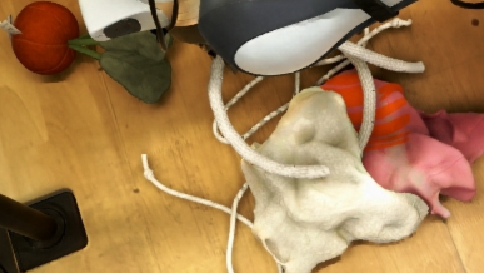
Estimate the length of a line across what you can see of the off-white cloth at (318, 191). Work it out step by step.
Physical span ≈ 13.5 cm
Opposite edges: (257, 240), (361, 158)
Span in pixels = √((361 − 257)² + (240 − 158)²) = 132 px
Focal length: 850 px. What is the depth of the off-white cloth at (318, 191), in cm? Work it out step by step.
Distance = focal length × physical span ÷ span in pixels = 850 × 13.5 ÷ 132 = 86.9 cm
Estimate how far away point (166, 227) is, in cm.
92.2
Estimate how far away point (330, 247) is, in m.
0.860
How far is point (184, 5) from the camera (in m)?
0.669
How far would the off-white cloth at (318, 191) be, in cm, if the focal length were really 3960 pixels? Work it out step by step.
Distance = focal length × physical span ÷ span in pixels = 3960 × 13.5 ÷ 132 = 405.0 cm
